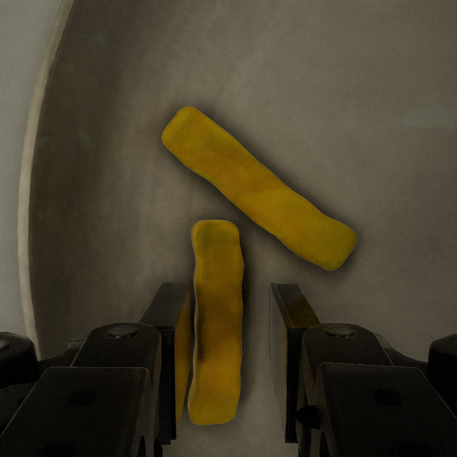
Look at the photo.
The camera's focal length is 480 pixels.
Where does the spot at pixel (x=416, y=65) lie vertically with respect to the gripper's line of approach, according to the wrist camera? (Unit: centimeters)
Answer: up by 6.5 cm
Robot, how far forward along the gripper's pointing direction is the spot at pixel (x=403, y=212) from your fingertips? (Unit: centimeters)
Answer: about 0.9 cm
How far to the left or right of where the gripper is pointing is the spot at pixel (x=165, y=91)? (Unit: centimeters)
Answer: left by 1.6 cm
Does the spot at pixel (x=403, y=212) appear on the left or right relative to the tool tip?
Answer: right
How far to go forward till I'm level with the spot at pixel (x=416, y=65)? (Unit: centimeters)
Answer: about 0.9 cm
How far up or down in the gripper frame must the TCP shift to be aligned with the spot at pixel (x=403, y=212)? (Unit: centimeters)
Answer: up by 2.7 cm
